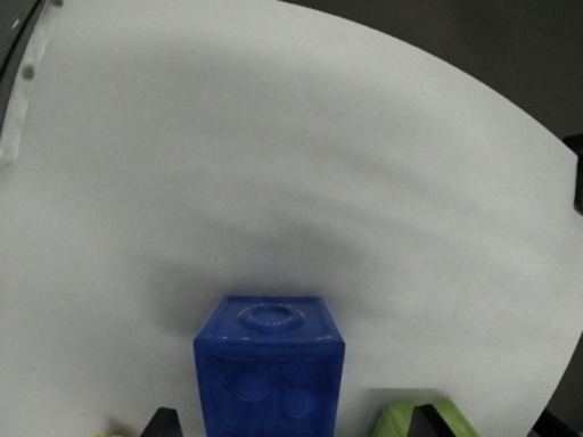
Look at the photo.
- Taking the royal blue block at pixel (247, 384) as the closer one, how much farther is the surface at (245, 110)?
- 4.9 cm
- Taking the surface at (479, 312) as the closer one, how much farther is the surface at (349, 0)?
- 70.9 cm
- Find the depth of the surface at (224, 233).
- 14.0 cm
